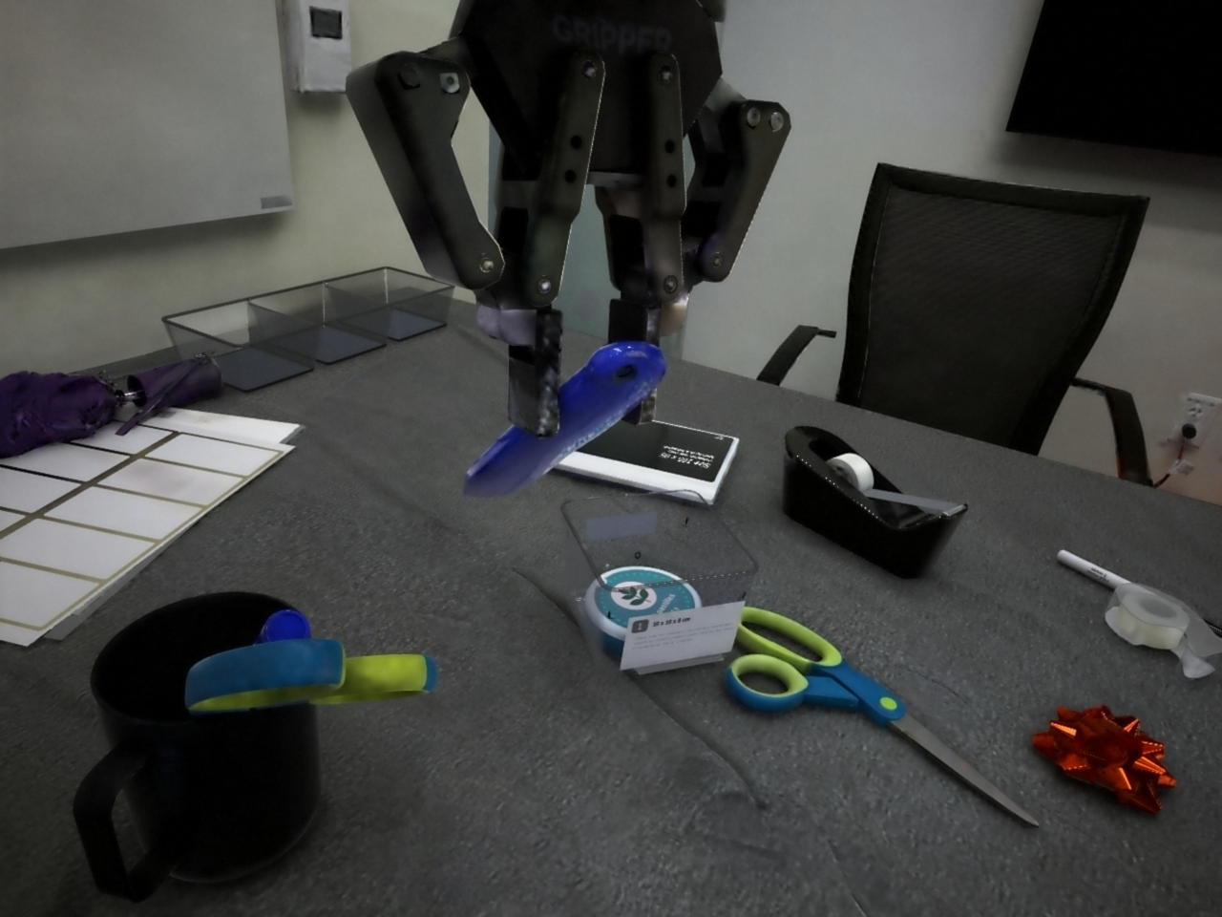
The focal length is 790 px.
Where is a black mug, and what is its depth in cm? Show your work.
Position in the image: (226, 778)
Opposite edges: (167, 604), (216, 881)
Apparent span = √((216 − 167)² + (881 − 604)²) = 281 px
Actual span ≈ 12.0 cm
Depth = focal length × actual span ÷ apparent span = 790 × 12.0 ÷ 281 = 33.7 cm
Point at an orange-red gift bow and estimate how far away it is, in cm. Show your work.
Position in the image: (1117, 766)
Opposite edges: (1092, 784), (1126, 715)
Apparent span = √((1126 − 1092)² + (784 − 715)²) = 77 px
Actual span ≈ 4.5 cm
Depth = focal length × actual span ÷ apparent span = 790 × 4.5 ÷ 77 = 46.2 cm
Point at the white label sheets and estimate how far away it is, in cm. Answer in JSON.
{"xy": [134, 479], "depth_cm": 63.3}
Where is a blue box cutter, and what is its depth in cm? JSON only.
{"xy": [586, 407], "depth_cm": 23.8}
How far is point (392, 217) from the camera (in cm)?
112.8
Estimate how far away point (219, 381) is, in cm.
78.1
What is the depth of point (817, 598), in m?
0.575
